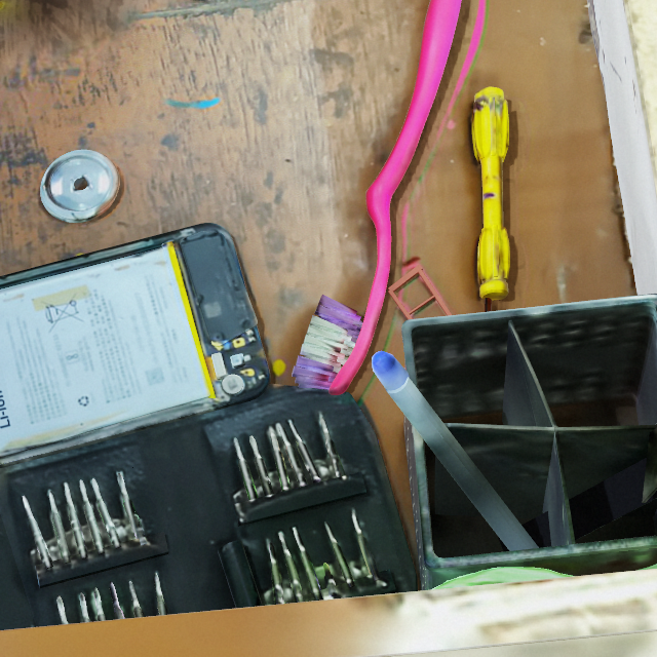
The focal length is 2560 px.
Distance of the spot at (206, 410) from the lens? 91.0 cm
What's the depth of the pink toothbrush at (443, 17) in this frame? 96.6 cm
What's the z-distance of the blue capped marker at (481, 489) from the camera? 82.8 cm
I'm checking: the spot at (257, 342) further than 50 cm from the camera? yes
